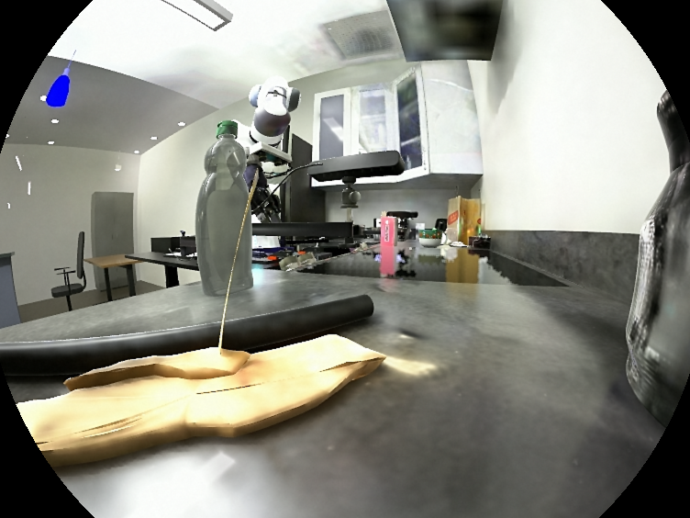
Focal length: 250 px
From the lens, point x=357, y=476 is about 6.0cm away.
Of the two, the pink sweetener box seen at x=387, y=231 and point x=408, y=23, the one nearest the camera is point x=408, y=23.
The straight-line distance between point x=462, y=332 and the pink sweetener box seen at x=387, y=231 is 106.1cm.
The distance from the camera to point x=525, y=309 is 21.3cm.
In this image, the depth of point x=506, y=301 is roughly 24.4cm.
Taking depth into account, point x=525, y=309 and point x=357, y=476 are 24.2cm apart.
Of point x=443, y=274 and point x=128, y=351, nearest the camera position is point x=128, y=351.
The camera's distance to point x=462, y=332 comes out to 17.6cm.
